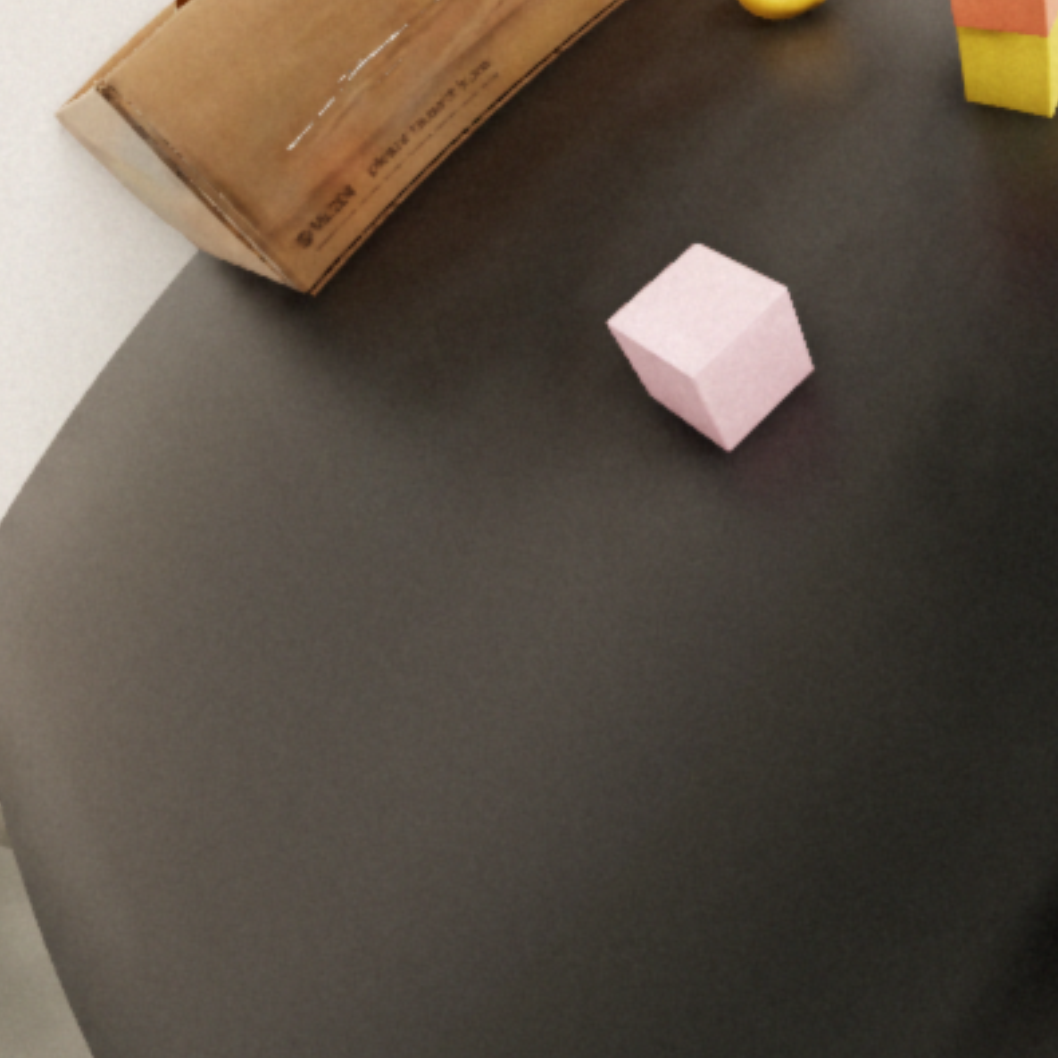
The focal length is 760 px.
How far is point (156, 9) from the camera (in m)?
0.356
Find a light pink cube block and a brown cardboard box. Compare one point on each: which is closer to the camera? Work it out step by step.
Light pink cube block: pixel (743, 349), depth: about 18.1 cm
Brown cardboard box: pixel (247, 89), depth: about 26.2 cm
Comparison: 18.1 < 26.2
Closer to the camera: light pink cube block
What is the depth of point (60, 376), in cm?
42.1
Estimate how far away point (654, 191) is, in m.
0.271
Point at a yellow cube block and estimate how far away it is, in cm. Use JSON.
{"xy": [1016, 81], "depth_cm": 21.0}
